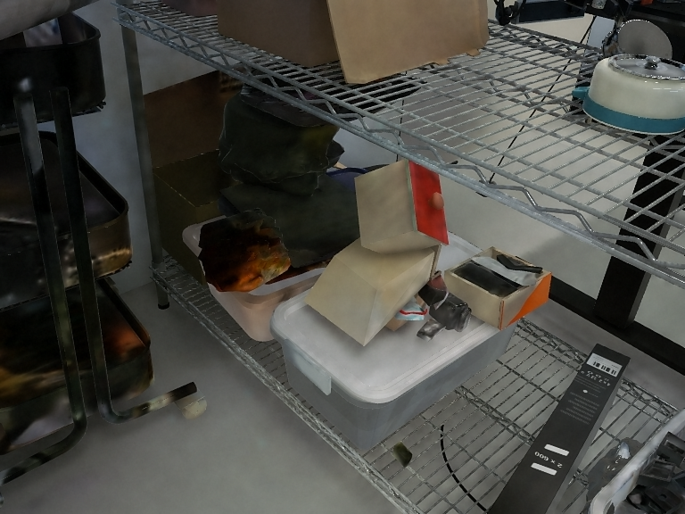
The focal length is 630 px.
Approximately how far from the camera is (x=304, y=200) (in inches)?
51.40

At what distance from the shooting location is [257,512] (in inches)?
43.59

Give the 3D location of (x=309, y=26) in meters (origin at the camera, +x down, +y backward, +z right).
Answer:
(-0.317, -0.870, -0.046)

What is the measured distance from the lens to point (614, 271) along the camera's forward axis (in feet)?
4.686

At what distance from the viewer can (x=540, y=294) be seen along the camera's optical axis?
3.659 feet

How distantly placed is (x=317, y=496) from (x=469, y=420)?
362mm

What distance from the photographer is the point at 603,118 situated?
30.24 inches

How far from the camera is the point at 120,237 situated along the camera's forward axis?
101.0cm

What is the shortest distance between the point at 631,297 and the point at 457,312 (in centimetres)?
57.6

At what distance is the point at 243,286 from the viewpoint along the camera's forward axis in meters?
1.051

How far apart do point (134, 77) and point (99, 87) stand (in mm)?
379

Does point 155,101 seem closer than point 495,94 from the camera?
No

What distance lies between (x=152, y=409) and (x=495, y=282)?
66.6 centimetres

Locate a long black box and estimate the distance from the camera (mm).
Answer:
(569, 432), 974 mm

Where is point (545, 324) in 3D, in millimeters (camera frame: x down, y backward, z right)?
(169, -1583, 508)

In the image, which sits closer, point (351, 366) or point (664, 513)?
point (664, 513)

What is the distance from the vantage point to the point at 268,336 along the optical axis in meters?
1.265

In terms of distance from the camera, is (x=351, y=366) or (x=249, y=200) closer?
(x=351, y=366)
